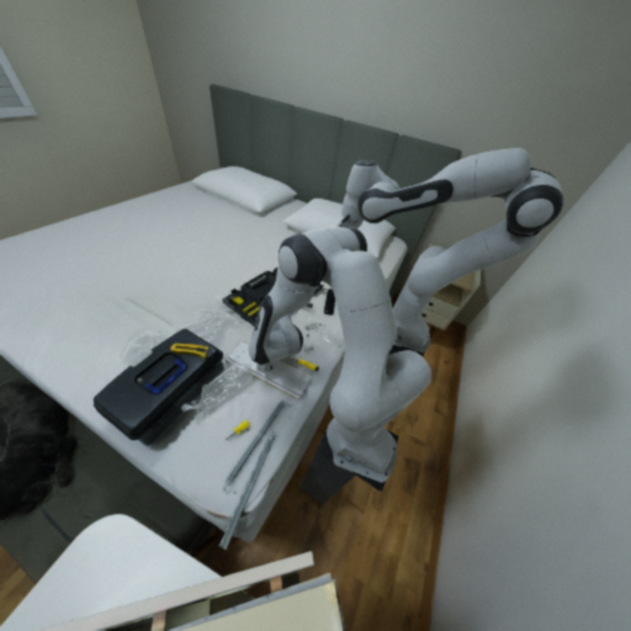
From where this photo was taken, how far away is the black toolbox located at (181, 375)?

roughly 0.84m

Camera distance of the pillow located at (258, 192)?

roughly 1.88m

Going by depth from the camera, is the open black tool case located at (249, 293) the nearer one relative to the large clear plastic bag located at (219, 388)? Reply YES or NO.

NO

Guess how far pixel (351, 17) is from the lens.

roughly 1.44m

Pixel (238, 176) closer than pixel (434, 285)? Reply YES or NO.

NO

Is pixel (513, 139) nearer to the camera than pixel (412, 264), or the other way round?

pixel (513, 139)

